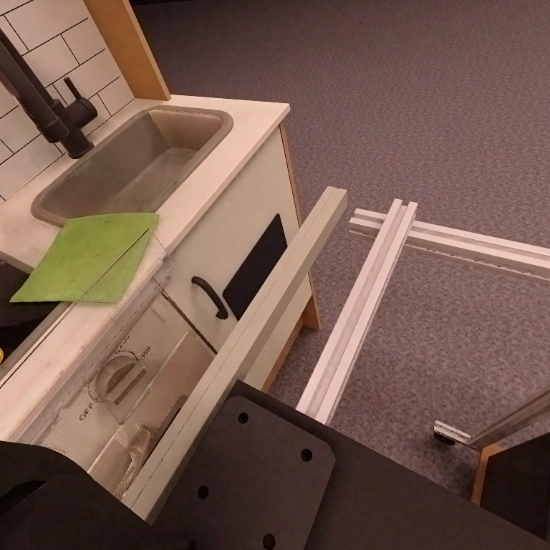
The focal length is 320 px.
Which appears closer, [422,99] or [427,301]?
[427,301]

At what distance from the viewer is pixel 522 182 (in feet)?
3.58

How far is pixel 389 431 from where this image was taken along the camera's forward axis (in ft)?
2.44

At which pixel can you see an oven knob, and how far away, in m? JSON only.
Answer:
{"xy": [119, 374], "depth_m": 0.296}

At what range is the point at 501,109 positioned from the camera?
1.34 meters

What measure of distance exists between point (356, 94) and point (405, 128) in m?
0.40

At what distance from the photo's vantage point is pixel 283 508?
0.514ft

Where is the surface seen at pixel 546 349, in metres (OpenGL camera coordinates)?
(0.654, -0.178, -0.781)

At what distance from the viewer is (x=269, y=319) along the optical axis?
241mm

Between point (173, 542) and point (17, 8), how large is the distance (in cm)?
54.8

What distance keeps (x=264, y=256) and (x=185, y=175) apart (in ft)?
0.58

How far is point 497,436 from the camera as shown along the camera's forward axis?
53.8cm

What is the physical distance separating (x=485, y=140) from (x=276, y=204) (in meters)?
1.18

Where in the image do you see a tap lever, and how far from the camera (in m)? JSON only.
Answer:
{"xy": [82, 100], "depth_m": 0.433}

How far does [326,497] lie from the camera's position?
167 mm

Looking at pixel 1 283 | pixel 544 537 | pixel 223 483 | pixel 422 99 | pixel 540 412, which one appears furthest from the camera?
pixel 422 99

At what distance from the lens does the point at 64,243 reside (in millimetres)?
331

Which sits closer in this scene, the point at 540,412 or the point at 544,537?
the point at 544,537

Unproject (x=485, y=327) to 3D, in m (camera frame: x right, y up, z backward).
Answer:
(0.543, -0.136, -0.838)
